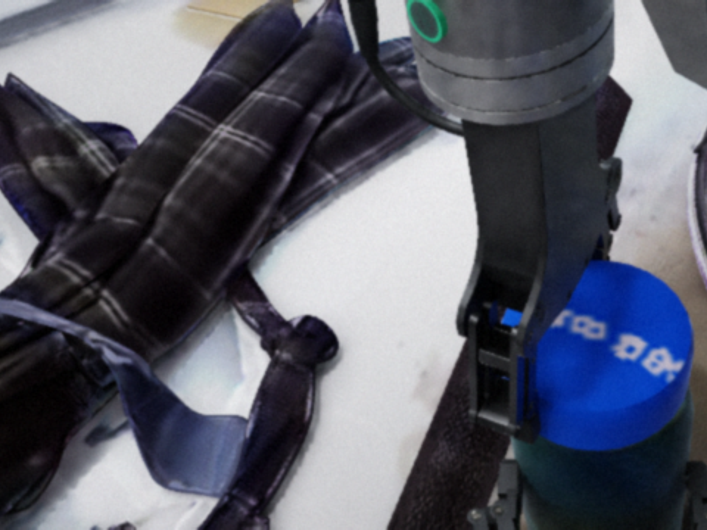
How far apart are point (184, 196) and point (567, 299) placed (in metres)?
0.328

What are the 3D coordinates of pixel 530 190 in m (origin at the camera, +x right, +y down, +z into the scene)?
(0.054, -0.022, 0.293)

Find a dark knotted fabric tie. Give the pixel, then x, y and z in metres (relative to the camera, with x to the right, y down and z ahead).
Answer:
(273,455), at (-0.043, 0.103, 0.526)

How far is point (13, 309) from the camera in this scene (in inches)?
21.68

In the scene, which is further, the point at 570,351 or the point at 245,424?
the point at 245,424

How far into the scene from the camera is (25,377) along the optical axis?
0.531m

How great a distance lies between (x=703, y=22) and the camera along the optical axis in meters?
0.222

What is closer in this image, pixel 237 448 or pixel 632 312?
pixel 632 312

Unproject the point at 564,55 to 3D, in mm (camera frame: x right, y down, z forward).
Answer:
(55, -55, 253)

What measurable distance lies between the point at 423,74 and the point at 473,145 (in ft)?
0.093

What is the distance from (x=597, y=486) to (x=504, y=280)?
0.114 metres

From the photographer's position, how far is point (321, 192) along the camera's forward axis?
2.155 ft

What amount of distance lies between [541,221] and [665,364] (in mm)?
88

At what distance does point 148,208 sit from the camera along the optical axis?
60.4cm

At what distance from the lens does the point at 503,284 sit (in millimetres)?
336

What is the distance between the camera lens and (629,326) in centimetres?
36.2

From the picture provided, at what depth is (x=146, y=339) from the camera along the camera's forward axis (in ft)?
1.874

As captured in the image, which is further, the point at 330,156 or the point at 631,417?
the point at 330,156
